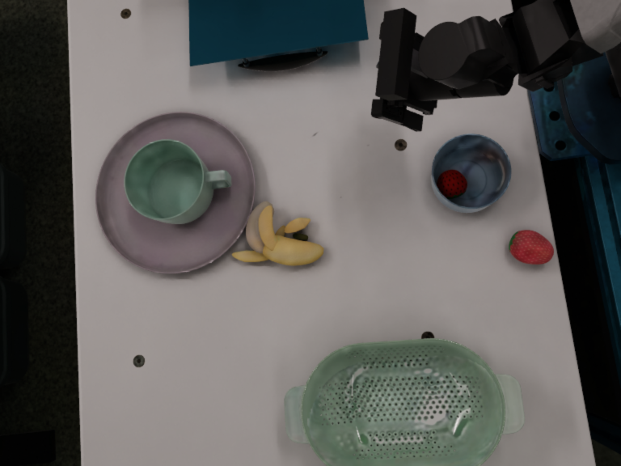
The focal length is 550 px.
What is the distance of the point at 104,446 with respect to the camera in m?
0.867

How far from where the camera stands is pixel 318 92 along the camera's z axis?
3.010 ft

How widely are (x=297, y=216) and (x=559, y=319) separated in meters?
0.423

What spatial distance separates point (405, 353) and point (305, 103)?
0.430m

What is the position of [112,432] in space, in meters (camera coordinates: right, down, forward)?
(-0.310, 0.312, 0.869)

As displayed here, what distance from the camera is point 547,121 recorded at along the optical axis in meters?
0.851

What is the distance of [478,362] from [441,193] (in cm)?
24.3

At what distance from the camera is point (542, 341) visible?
0.813 m

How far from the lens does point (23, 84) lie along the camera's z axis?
1652mm

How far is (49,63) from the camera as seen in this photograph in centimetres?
165.2

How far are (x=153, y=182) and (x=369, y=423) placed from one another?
51.3cm

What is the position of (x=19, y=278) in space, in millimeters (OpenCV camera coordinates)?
(-814, 128, 1554)

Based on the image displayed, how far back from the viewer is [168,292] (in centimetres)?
89.4

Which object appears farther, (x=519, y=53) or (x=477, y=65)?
(x=519, y=53)

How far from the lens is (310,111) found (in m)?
0.914

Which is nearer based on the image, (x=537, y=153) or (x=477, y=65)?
(x=477, y=65)

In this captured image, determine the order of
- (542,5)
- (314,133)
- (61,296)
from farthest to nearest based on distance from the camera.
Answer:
1. (61,296)
2. (314,133)
3. (542,5)

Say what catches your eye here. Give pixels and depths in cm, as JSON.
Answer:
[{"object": "green colander", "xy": [300, 401], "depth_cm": 74.7}, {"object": "red strawberry", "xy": [449, 180], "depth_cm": 82.3}, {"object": "blue grey bowl", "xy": [482, 175], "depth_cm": 85.8}, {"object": "green cup", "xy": [170, 165], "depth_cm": 92.0}]
